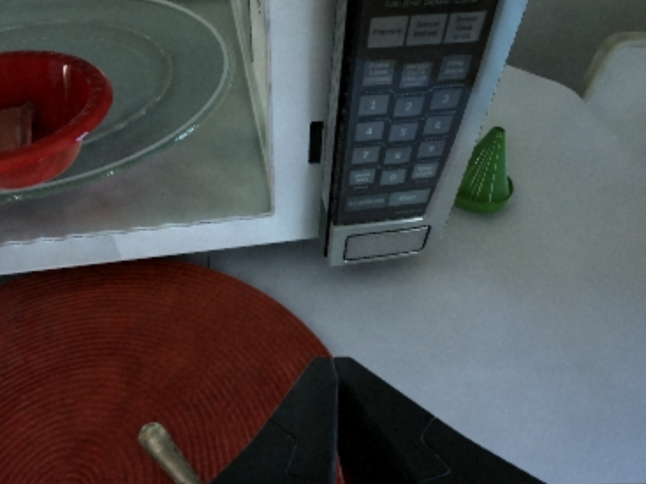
1. Where along the depth axis is the utensil at pixel (159, 437), counting from the camera?
Options: 66 cm | 43 cm | 28 cm | 102 cm
28 cm
2. Quick one: depth of the surface at (106, 328)?
Options: 18 cm | 5 cm | 10 cm | 33 cm
33 cm
3. Who's farther from the camera here, the surface at (613, 199) or the surface at (71, 88)?
Options: the surface at (613, 199) | the surface at (71, 88)
the surface at (613, 199)
4. The surface at (138, 296) and the utensil at pixel (159, 437): distance?
Options: 11 cm | 45 cm | 89 cm | 23 cm
11 cm
5. the depth at the surface at (138, 296)?
Options: 24 cm | 35 cm
35 cm
6. How far into the scene is the surface at (622, 64), counting from the camera?
Options: 60 cm | 126 cm
60 cm
7. How far does the camera sit from the surface at (176, 236)?
Options: 34 cm | 8 cm | 16 cm
34 cm
8. What distance is the surface at (433, 308) from the camera at?
Options: 77 cm | 37 cm
37 cm
